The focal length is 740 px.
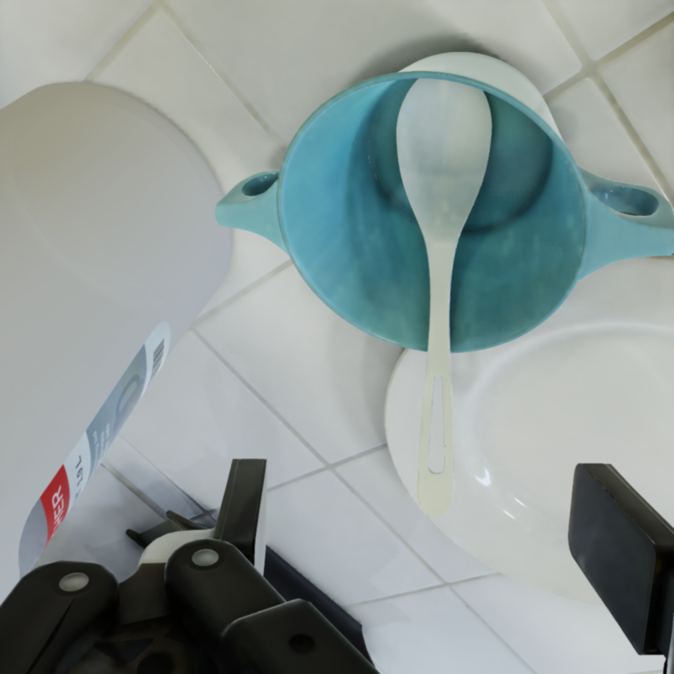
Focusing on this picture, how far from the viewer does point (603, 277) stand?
26.8 centimetres

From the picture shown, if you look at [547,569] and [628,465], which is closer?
[628,465]

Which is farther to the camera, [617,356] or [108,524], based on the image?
[108,524]

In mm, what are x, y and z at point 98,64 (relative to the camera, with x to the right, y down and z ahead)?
(-97, -111, 301)

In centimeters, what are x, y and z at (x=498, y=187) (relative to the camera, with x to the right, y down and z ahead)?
(6.0, -5.6, 27.5)

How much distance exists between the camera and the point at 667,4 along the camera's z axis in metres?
0.23

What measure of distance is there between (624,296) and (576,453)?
99 mm

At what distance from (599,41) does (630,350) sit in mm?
123

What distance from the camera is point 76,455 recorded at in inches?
9.07

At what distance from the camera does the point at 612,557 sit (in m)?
0.14

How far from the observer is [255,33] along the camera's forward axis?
27.3cm

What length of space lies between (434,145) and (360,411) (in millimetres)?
161

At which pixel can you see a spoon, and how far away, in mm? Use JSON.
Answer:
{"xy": [432, 112], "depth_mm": 259}

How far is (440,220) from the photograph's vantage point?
255 millimetres

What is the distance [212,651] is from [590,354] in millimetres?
245

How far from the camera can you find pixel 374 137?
277 millimetres

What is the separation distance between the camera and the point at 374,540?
44.5cm

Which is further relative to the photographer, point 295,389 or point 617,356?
point 295,389
